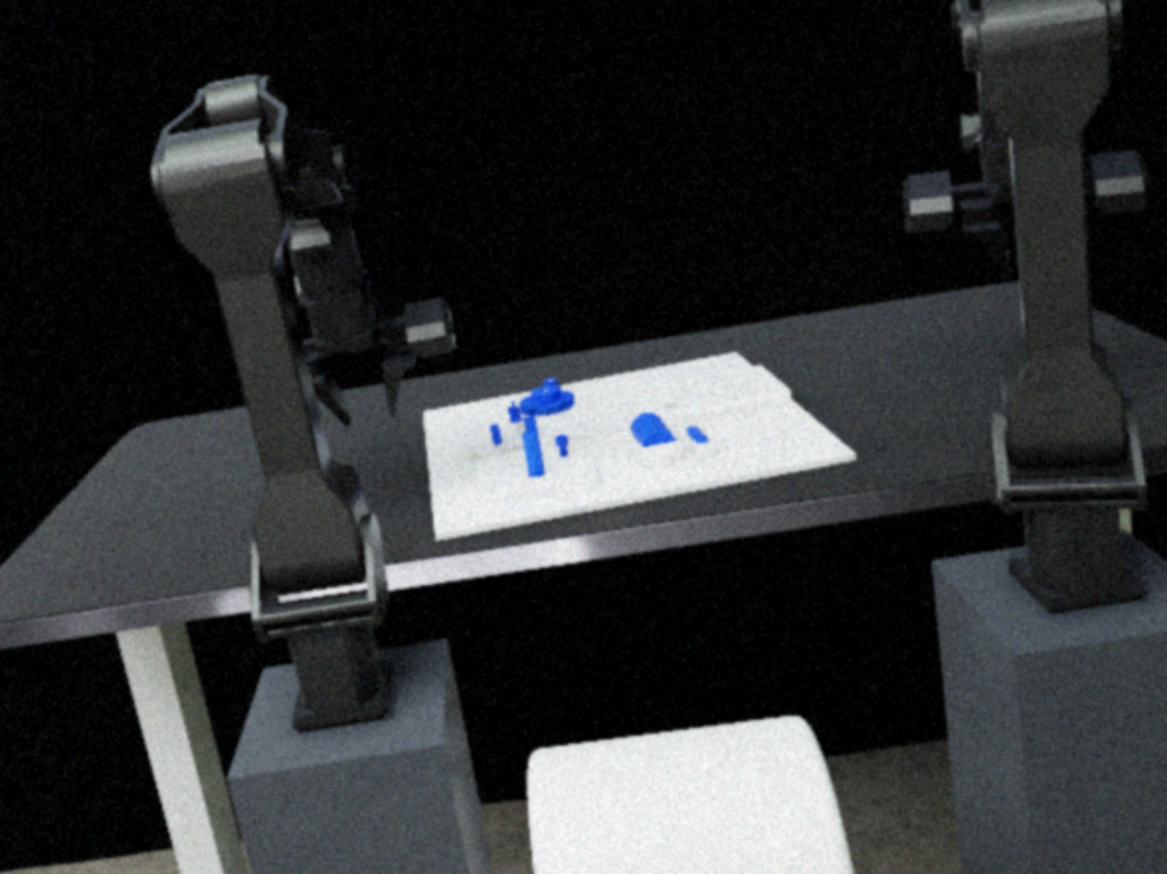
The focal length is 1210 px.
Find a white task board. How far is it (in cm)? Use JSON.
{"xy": [711, 394], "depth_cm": 127.8}
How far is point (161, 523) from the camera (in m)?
1.255
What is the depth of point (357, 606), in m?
0.789
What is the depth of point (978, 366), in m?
1.274
